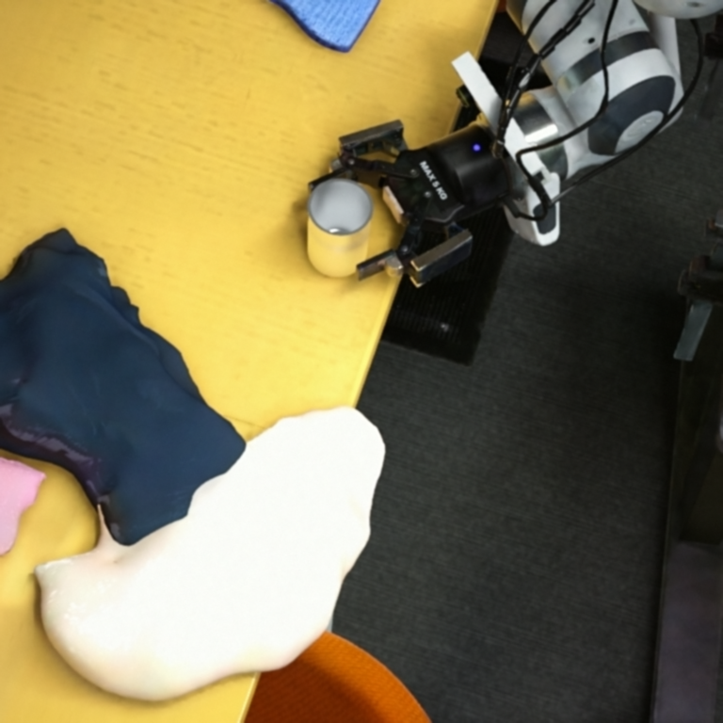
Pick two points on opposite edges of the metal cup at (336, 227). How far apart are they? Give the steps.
Physical size ≈ 5.5 cm
Edge pixels: (308, 227), (369, 227)
Apparent size = 369 − 308 = 61 px
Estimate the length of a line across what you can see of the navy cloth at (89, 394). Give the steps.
Physical size ≈ 16.0 cm
Edge pixels: (17, 454), (161, 336)
Apparent size = √((161 − 17)² + (454 − 336)²) = 186 px
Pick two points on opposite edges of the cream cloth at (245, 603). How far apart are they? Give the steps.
Physical size ≈ 16.2 cm
Edge pixels: (194, 493), (276, 669)
Apparent size = √((276 − 194)² + (669 − 493)²) = 194 px
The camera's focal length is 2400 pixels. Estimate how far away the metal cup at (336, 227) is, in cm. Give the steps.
Depth = focal length × physical size ÷ apparent size = 2400 × 5.5 ÷ 61 = 216.4 cm
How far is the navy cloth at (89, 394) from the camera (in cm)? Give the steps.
Depth = focal length × physical size ÷ apparent size = 2400 × 16.0 ÷ 186 = 206.5 cm
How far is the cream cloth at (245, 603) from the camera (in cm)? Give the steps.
Depth = focal length × physical size ÷ apparent size = 2400 × 16.2 ÷ 194 = 200.4 cm
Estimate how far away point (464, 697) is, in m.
2.772
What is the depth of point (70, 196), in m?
2.187
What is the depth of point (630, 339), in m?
2.986
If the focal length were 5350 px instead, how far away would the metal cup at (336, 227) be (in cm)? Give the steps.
Depth = focal length × physical size ÷ apparent size = 5350 × 5.5 ÷ 61 = 482.4 cm
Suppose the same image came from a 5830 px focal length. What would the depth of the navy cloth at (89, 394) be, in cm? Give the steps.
Depth = focal length × physical size ÷ apparent size = 5830 × 16.0 ÷ 186 = 501.5 cm
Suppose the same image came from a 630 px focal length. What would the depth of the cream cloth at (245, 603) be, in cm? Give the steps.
Depth = focal length × physical size ÷ apparent size = 630 × 16.2 ÷ 194 = 52.6 cm
